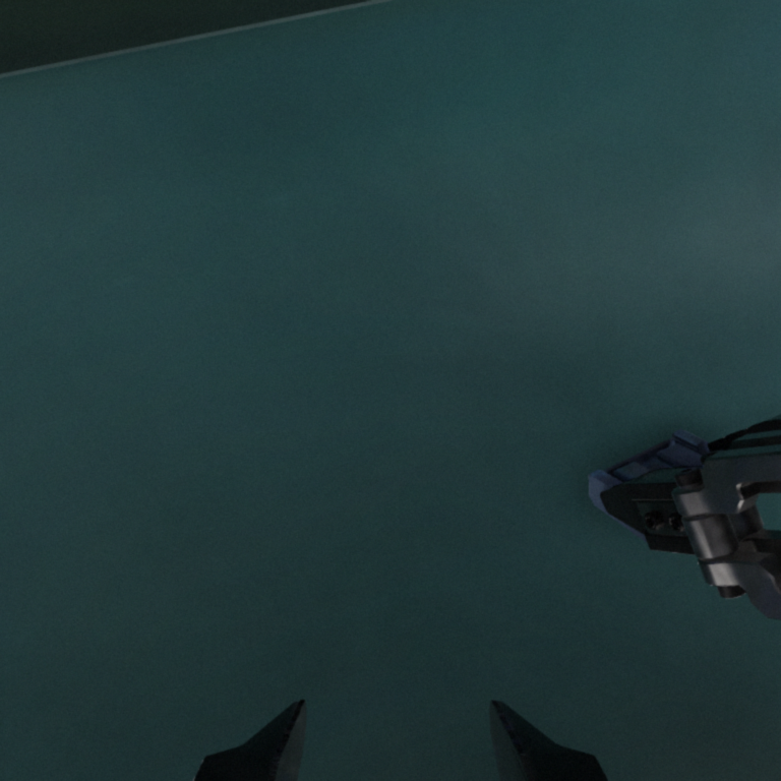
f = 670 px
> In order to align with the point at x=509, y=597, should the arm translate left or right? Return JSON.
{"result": "right"}
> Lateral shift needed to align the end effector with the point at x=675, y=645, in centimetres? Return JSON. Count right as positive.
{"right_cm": 11.2}
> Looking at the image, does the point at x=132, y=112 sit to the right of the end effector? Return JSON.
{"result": false}
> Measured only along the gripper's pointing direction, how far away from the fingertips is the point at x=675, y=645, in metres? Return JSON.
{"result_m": 0.118}
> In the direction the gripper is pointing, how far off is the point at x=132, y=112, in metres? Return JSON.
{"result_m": 0.108}
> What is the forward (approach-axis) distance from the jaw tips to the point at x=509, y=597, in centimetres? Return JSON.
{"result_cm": 11.6}
